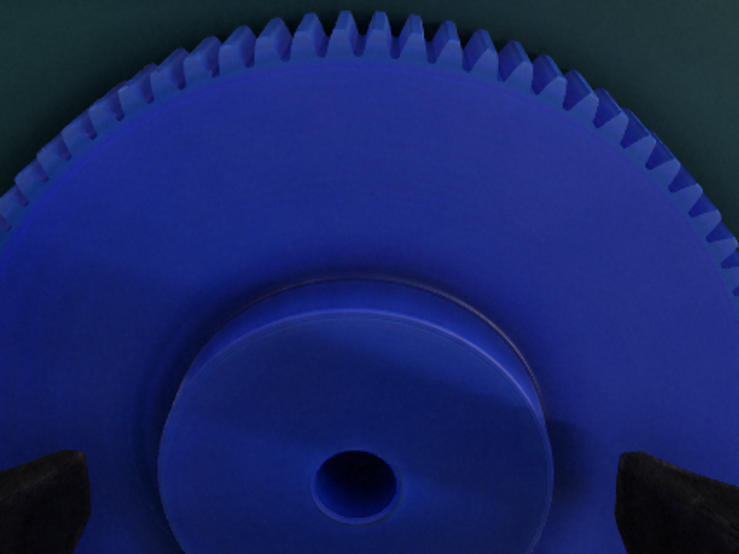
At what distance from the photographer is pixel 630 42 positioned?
136 mm

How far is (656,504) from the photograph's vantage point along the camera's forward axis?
0.120 m

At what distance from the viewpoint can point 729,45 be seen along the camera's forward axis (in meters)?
0.136

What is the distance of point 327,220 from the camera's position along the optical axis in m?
0.132

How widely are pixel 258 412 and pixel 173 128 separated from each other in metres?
0.039

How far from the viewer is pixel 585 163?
12.7cm

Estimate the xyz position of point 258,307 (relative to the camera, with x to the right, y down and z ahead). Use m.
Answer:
(-0.015, 0.004, 0.135)

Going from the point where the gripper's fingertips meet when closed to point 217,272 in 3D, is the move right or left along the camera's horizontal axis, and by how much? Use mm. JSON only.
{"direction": "left", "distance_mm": 19}

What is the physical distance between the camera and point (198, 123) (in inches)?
5.00

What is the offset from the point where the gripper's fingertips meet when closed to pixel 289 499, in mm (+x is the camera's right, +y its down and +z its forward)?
(-9, 3, 5)

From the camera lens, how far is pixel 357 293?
131 millimetres

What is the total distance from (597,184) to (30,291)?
0.079m

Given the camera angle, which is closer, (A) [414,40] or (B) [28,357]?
(A) [414,40]

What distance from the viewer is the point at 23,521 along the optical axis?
118 millimetres

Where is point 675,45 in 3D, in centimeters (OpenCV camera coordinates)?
(4.3, -3.2, 13.6)

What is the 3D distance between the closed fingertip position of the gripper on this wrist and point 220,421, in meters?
0.020

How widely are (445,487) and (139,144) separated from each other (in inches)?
2.46

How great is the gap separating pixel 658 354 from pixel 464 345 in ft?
0.101

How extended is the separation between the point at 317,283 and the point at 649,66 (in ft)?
0.183

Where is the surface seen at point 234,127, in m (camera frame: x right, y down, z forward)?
(-0.017, -0.019, 0.127)

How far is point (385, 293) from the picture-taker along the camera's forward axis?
13.1 cm

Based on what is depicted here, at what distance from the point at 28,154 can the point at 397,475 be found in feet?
0.234
